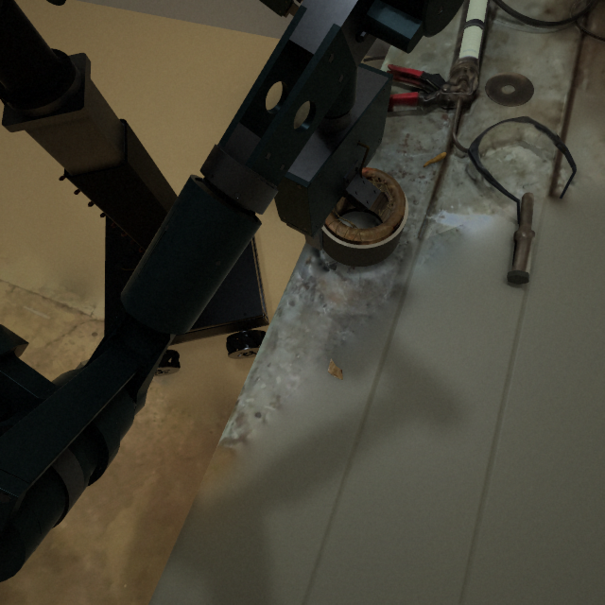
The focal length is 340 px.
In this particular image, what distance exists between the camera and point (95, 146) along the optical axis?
2.244ft

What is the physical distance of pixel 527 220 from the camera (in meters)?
0.570

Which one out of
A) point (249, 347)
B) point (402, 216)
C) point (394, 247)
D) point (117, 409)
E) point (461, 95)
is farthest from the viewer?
point (249, 347)

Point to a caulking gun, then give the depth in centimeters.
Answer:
(468,64), 64.2 centimeters

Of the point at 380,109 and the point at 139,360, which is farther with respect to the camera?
the point at 380,109

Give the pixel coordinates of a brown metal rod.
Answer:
[520,277]

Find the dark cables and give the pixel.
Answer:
(551, 25)

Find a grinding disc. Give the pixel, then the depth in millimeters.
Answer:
[527,93], 682 millimeters

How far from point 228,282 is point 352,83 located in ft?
3.296

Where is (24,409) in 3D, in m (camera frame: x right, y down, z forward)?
(-0.165, 0.064, 0.204)

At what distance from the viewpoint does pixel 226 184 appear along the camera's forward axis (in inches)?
7.84

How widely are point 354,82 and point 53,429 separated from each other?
0.307m

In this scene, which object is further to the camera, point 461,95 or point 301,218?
point 461,95

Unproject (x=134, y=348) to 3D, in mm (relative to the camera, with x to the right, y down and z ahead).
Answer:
(-124, 34, 254)

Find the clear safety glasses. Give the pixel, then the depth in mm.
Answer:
[527,129], 628 mm

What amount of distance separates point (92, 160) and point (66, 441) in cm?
72.5

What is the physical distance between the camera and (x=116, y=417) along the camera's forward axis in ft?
0.758

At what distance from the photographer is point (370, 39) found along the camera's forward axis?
19.9cm

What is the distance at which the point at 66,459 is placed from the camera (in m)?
0.186

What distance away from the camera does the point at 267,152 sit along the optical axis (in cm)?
19.9

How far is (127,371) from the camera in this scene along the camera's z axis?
23.8cm

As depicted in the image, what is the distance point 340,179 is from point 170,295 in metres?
0.218
